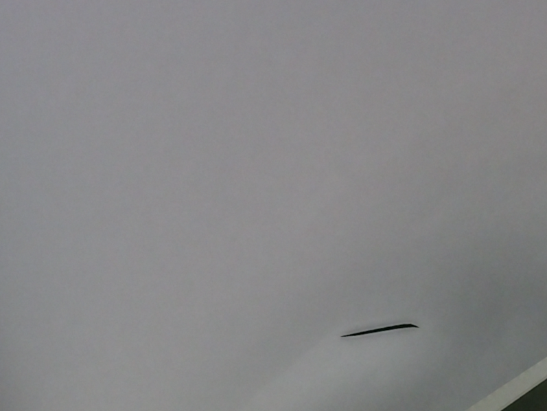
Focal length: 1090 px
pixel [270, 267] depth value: 495 mm.
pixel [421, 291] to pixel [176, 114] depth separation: 179 mm.
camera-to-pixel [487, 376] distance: 695 mm.
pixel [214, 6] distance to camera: 388 mm.
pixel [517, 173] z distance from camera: 575 mm.
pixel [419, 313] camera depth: 598 mm.
